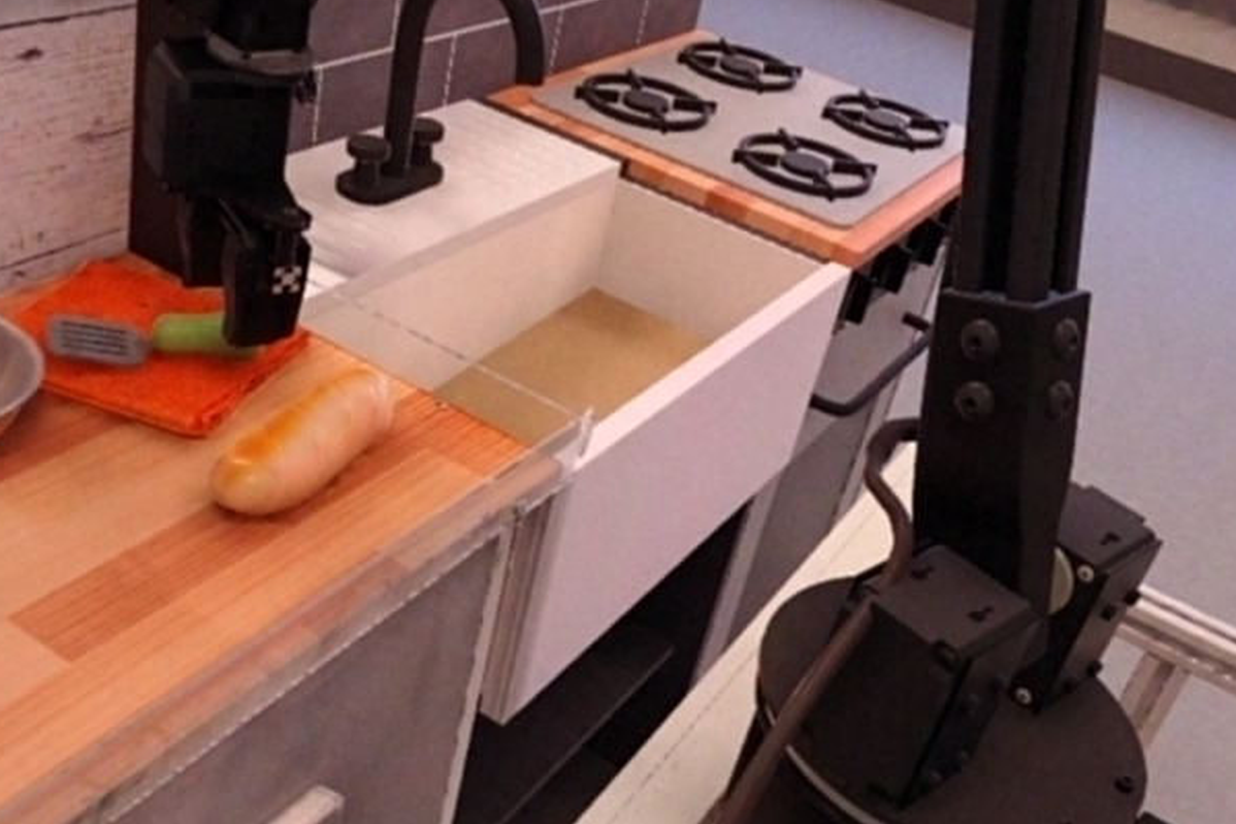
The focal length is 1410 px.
What's the toy bread roll at (353, 405)'s width? I need it in centimetres. No need to be exact.
I'd estimate 3 cm.
